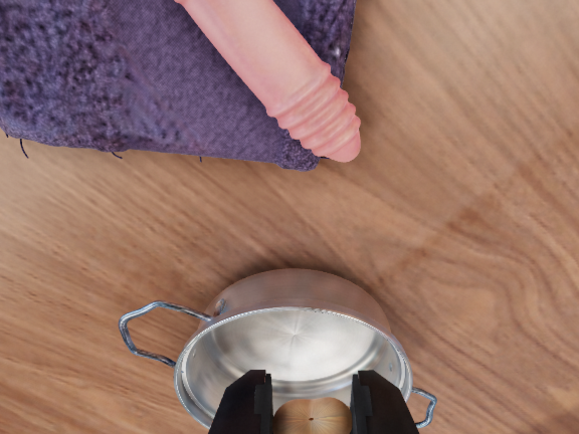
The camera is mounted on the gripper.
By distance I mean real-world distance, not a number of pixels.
- distance between point 335,152 and point 36,328: 17.1 cm.
- est. distance point 181,418 to point 501,11: 24.9 cm.
- distance camera to point 485,206: 16.7 cm.
- point 501,11 z-depth: 12.8 cm.
